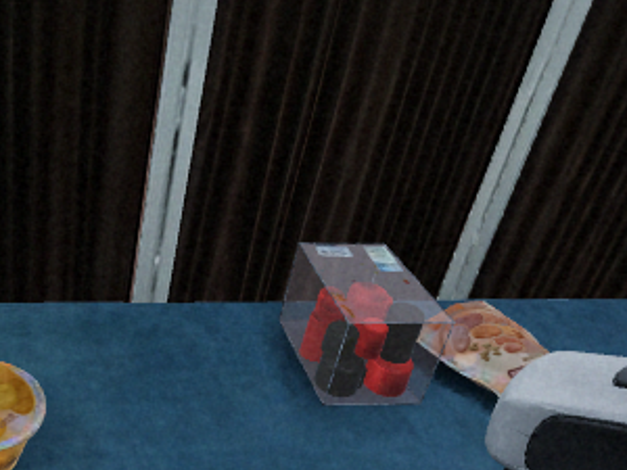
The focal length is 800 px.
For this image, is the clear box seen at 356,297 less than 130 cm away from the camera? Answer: yep
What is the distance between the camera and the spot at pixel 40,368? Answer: 58.3 cm
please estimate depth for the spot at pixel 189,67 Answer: 105.3 cm
